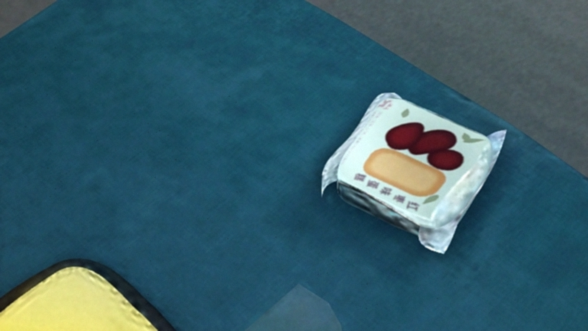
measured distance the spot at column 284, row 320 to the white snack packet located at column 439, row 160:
13.8 centimeters
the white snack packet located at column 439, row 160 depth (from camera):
53.5 centimeters
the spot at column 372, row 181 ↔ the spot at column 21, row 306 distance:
23.1 centimeters
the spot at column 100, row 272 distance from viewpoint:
53.7 centimeters
